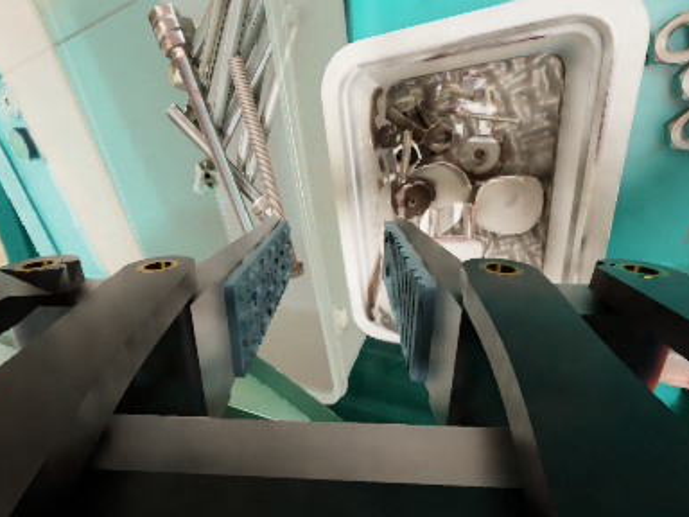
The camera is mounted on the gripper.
How far is the bolts located at (221, 112) from where the picture was taken, in centimeters? Format: JSON
=> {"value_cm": 20.5}
How far is the pale rounded disc located at (510, 209) from where the picture was taken, in centimeters? Format: JSON
=> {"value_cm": 16.7}
How far is pixel (212, 383) from where the picture was taken, in centimeters? Format: JSON
=> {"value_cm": 5.5}
How far is pixel (433, 63) from where the picture was taken, in centimeters? Format: JSON
=> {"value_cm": 14.6}
